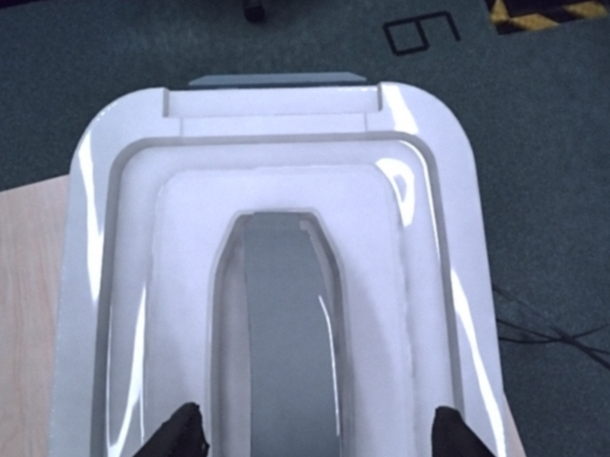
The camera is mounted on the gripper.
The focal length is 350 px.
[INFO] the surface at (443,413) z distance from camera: 81 millimetres.
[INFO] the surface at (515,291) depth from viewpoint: 848 millimetres.
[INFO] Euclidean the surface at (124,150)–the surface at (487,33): 1140 millimetres.
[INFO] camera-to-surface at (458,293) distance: 133 millimetres.
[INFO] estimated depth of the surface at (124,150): 147 millimetres.
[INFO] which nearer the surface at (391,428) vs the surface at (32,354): The surface at (391,428).
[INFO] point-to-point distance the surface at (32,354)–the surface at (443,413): 304 millimetres.
